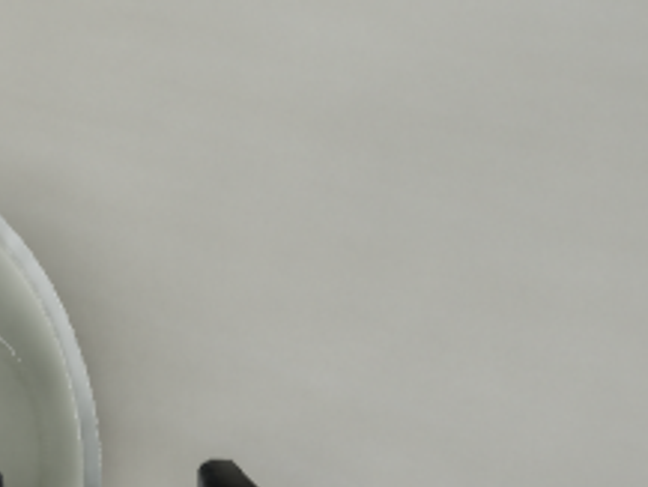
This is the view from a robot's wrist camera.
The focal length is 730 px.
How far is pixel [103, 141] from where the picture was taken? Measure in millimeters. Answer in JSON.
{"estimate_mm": 180}
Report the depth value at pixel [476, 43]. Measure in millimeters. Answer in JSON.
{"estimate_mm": 175}
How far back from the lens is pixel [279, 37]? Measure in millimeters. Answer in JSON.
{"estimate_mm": 180}
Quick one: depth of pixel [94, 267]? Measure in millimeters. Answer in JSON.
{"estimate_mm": 174}
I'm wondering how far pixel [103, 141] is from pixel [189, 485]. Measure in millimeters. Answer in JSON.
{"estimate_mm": 87}
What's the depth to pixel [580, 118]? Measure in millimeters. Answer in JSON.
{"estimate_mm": 170}
